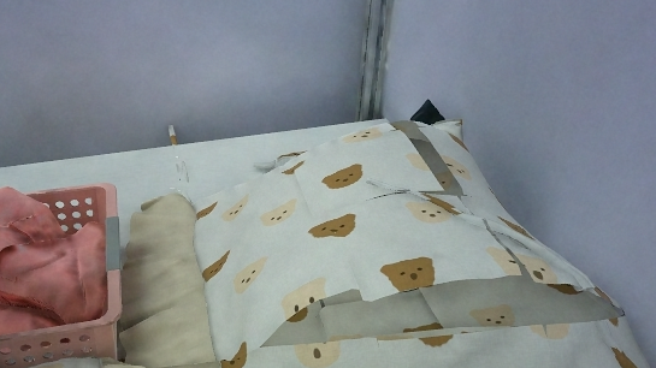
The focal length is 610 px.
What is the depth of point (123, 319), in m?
0.56
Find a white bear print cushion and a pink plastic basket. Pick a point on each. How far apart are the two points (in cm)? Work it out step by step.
White bear print cushion: at (396, 367), depth: about 41.0 cm
Pink plastic basket: at (107, 345), depth: about 51.6 cm
Offset across the image: about 22.2 cm
Depth offset = 51.6 - 41.0 = 10.6 cm
Total distance = sqrt(offset across the image^2 + depth offset^2) = sqrt(22.2^2 + 10.6^2) = 24.6 cm
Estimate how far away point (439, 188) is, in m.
0.52
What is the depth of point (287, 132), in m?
0.89
